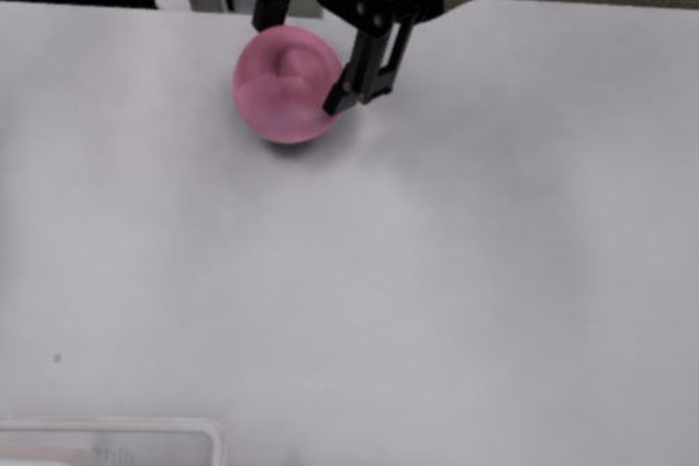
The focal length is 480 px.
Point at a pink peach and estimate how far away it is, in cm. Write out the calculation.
Location: (282, 95)
Edges: (285, 143), (289, 25)
Size in pixels = √((289 − 285)² + (143 − 25)²) = 118 px
Physical size ≈ 6.5 cm
Distance from the camera = focal length × physical size / size in pixels = 480 × 6.5 / 118 = 26.4 cm
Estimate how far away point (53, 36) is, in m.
0.313
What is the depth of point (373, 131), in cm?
30.1
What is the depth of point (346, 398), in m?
0.252
